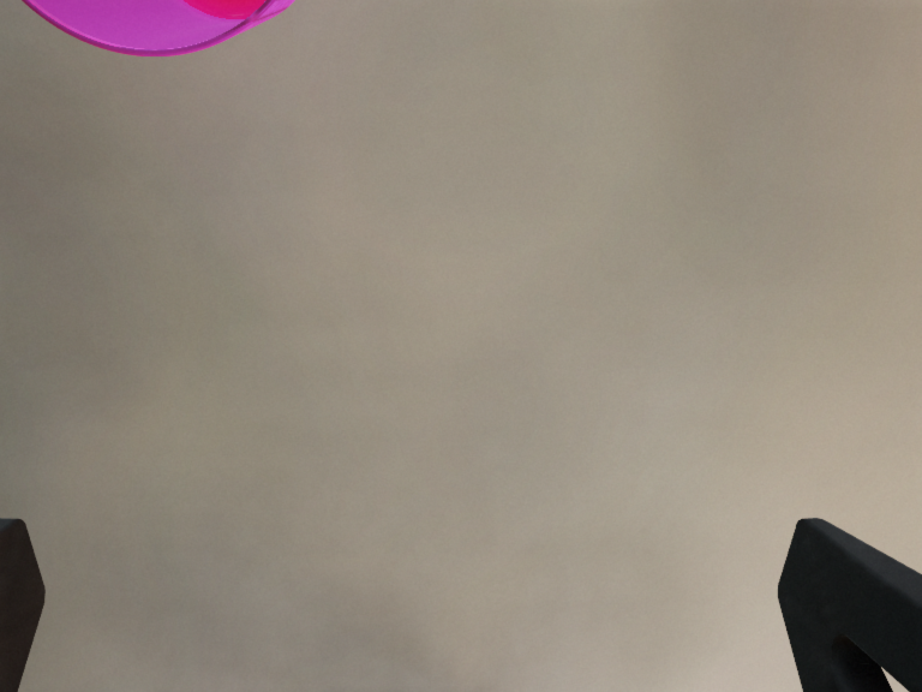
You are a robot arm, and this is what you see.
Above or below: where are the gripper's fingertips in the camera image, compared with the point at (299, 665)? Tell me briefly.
The gripper's fingertips appear above the point at (299, 665) in the camera image.
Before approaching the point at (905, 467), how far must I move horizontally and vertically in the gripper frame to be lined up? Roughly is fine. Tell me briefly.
Move 18 cm right and 11 cm down.
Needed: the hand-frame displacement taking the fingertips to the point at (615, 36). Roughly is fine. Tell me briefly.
Estimate: 6 cm right, 3 cm up and 19 cm forward.
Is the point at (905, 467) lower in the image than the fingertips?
No.
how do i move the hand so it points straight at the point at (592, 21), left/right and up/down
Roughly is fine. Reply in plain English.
5 cm right and 4 cm up in the end effector's frame.
